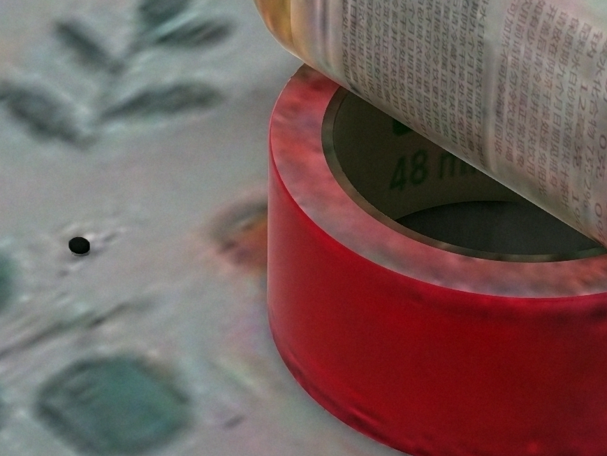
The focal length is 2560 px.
<question>Which is the far one, pixel x=145, y=72 or pixel x=380, y=419? Reply in plain English.</question>
<answer>Of pixel x=145, y=72 and pixel x=380, y=419, the one farther from the camera is pixel x=145, y=72.</answer>
<question>Quick one: depth of pixel x=69, y=201 in inches? Roughly is fine. Reply in plain English.</question>
<answer>The image puts pixel x=69, y=201 at a depth of 22 inches.</answer>
<question>40 inches: is pixel x=553, y=40 farther than that from the camera?</question>
<answer>nope</answer>
<question>Depth estimate for pixel x=270, y=401, please. In inches, please. Roughly is fine. Reply in plain English.</question>
<answer>Looking through the camera, pixel x=270, y=401 is about 21 inches away.</answer>
<question>need distance pixel x=145, y=72 to pixel x=553, y=40
In inches, please. Roughly is fine. Reply in plain English.</question>
<answer>The distance separating pixel x=145, y=72 and pixel x=553, y=40 is roughly 7 inches.</answer>
<question>Depth of pixel x=594, y=401 from the viewer in inches? Roughly is fine. Reply in plain English.</question>
<answer>Relative to the camera, pixel x=594, y=401 sits at a depth of 20 inches.</answer>
<question>Say whether pixel x=320, y=364 is located less than 40 inches from the camera that shot this.</question>
<answer>yep</answer>
